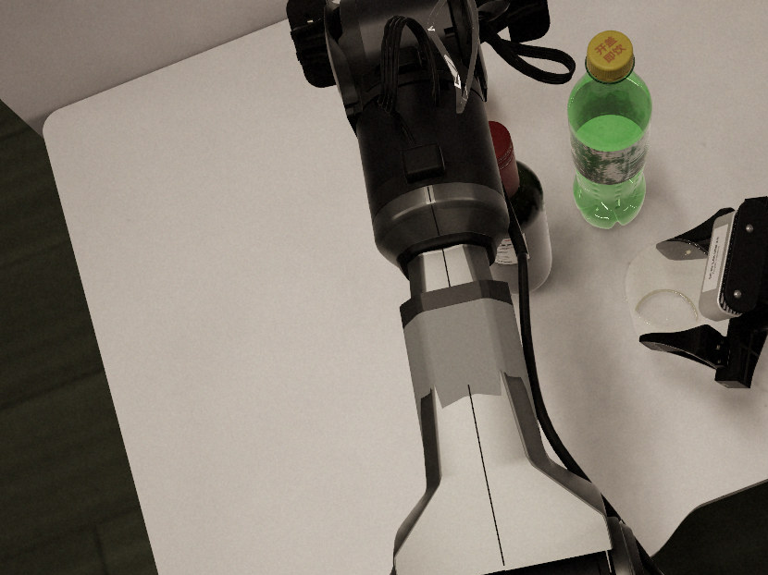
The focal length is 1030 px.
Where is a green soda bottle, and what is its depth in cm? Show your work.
Pixel: (601, 120)
Endpoints: (569, 129), (650, 129)
Size in pixels = 650 - 569 = 81 px
True size: about 6.0 cm
Distance = focal length * true size / size in pixels = 1030 * 6.0 / 81 = 76.3 cm
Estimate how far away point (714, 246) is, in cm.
69.8
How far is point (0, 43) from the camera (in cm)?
90.7
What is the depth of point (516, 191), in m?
0.74
